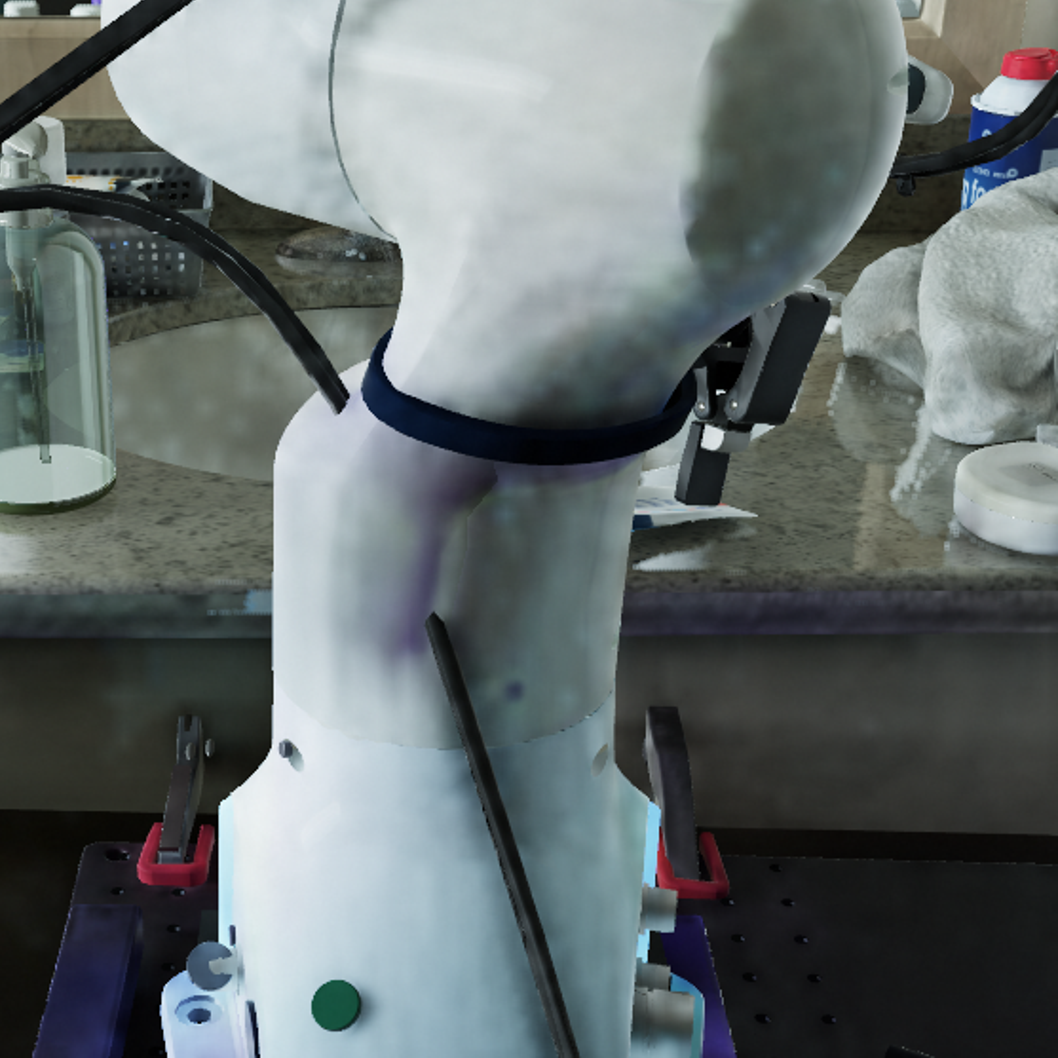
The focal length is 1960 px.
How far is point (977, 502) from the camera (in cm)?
88.5
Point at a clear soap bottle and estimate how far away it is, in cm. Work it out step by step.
Position in the image: (40, 390)
Edges: (23, 228), (40, 514)
Size in pixels = √((40 − 23)² + (514 − 228)²) = 287 px
True size ≈ 13.2 cm
Distance from the camera = focal length × true size ÷ size in pixels = 1960 × 13.2 ÷ 287 = 90.1 cm
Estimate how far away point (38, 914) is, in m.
0.811
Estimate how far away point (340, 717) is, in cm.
58.8
